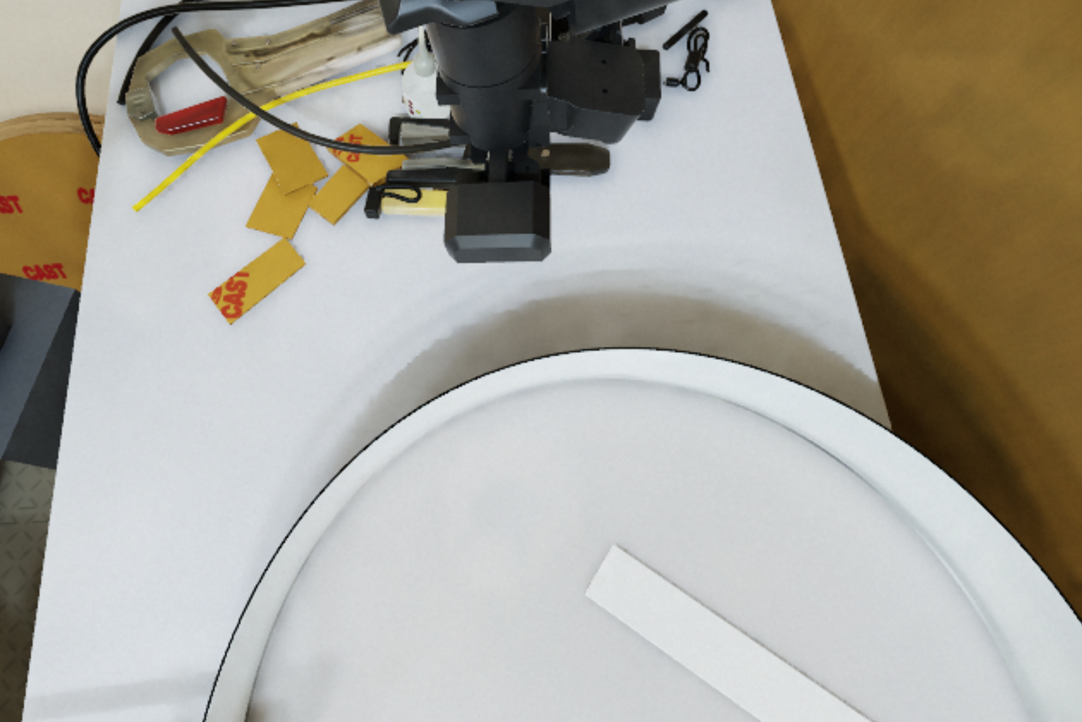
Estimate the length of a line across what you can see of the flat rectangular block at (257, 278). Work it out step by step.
Actual size ≈ 7.6 cm
Opposite edges: (219, 309), (294, 249)
Apparent size = √((294 - 219)² + (309 - 249)²) = 96 px
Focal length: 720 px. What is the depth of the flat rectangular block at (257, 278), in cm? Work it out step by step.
Depth = focal length · actual size / apparent size = 720 · 7.6 / 96 = 57.0 cm
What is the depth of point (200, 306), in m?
0.582
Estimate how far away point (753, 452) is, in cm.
51.5
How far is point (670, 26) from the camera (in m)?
0.658
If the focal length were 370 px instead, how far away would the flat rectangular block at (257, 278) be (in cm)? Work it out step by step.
Depth = focal length · actual size / apparent size = 370 · 7.6 / 96 = 29.3 cm
